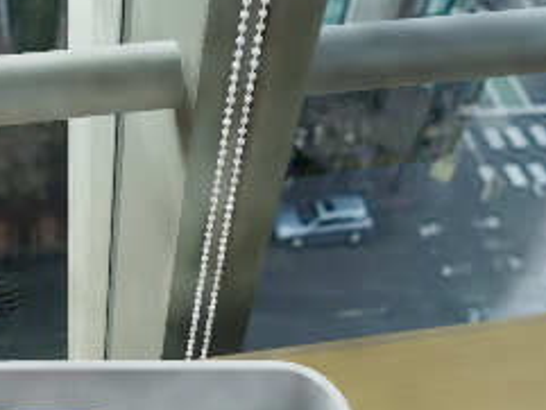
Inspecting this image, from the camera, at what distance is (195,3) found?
0.476 metres

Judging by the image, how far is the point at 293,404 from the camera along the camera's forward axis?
431 millimetres

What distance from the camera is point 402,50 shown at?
0.557m

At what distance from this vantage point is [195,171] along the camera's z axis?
536mm

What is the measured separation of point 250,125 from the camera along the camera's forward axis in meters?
0.522

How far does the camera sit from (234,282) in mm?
624

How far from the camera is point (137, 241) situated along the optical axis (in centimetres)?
71.5

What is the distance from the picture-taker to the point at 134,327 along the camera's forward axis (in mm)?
769

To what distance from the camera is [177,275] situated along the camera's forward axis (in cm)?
60.1
